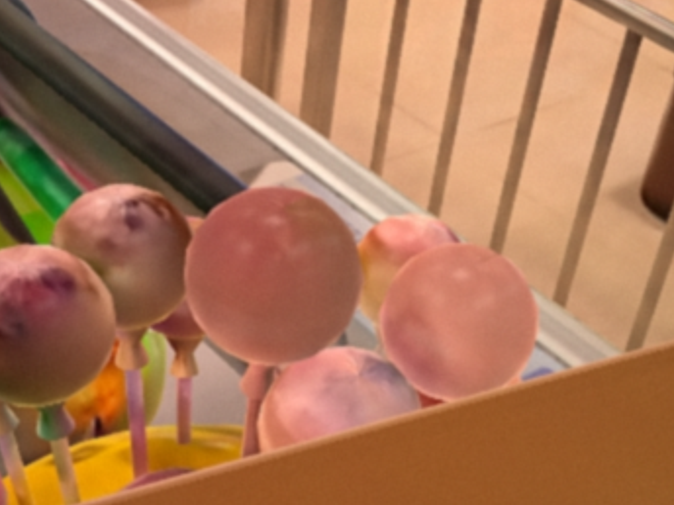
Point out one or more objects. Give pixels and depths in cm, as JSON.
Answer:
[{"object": "lollipop", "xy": [49, 337], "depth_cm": 19.7}, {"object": "green pen", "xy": [30, 153], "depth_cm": 37.6}]

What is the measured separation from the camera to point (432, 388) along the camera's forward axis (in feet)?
0.66

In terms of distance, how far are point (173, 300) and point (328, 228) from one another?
2.30 inches

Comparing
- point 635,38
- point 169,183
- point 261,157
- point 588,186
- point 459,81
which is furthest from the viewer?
point 459,81

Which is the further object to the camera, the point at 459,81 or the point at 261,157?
the point at 459,81

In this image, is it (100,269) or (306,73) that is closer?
(100,269)

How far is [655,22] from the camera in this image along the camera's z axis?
1500 mm

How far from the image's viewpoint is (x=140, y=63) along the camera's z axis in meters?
0.98

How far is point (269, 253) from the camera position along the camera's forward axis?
0.571ft

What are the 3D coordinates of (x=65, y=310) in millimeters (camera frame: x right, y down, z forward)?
(-44, 10, 198)

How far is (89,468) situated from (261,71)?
6.366ft

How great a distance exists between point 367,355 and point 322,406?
1.3 centimetres

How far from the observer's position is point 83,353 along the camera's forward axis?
0.659 ft

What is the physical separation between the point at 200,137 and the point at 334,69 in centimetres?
118.4

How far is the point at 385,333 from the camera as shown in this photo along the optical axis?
0.669 ft

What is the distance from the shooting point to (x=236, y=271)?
17.5cm

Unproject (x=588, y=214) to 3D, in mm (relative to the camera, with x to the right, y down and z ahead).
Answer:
(361, -55, 1691)

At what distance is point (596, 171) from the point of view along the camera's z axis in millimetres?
1649
